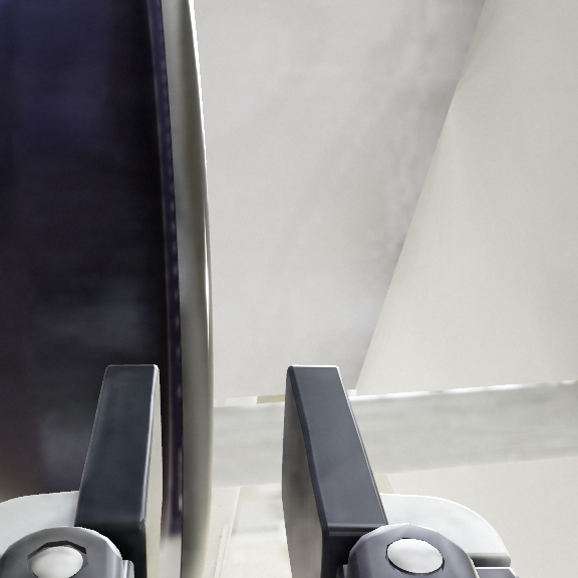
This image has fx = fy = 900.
<question>how far forward along the approach axis is the point at (451, 235) relative to the finger tips</question>
<answer>37.0 cm</answer>
<question>Suppose you drive the end effector forward by 20 cm. Would you still come up short of the point at (449, 12)?</question>
<answer>yes</answer>
<question>Vertical misalignment, gripper frame, to the point at (449, 12): how much and which way?</question>
<answer>up: 2.6 cm</answer>
<question>How big is the sideways gap from the hand to the point at (449, 12), and which way?</question>
<answer>right: 12.0 cm</answer>
